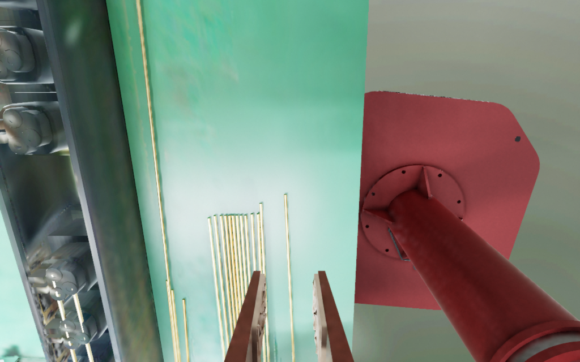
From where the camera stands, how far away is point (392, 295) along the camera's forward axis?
885 mm

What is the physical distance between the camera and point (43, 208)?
24.2 centimetres

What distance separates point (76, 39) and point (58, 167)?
4.39 inches

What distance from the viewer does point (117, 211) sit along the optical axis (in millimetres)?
239

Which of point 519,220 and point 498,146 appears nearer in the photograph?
point 498,146

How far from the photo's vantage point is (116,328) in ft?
0.78

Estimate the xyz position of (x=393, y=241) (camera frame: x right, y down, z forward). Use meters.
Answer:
(0.261, 0.153, 0.818)

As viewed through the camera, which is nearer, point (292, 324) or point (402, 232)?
point (292, 324)

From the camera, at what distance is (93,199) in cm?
21.0

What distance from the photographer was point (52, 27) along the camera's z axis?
175 millimetres

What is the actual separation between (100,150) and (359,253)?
2.395 ft

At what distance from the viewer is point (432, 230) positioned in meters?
0.60

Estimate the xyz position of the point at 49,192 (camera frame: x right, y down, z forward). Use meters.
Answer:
(-0.183, 0.008, 0.247)

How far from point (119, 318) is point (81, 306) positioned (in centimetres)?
2.9

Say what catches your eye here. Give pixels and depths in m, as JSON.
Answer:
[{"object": "long brass rod", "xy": [162, 231], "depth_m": 0.275}]

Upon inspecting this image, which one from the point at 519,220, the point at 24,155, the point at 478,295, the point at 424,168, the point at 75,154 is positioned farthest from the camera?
the point at 519,220

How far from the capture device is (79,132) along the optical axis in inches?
7.74

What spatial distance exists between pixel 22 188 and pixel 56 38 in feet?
0.36
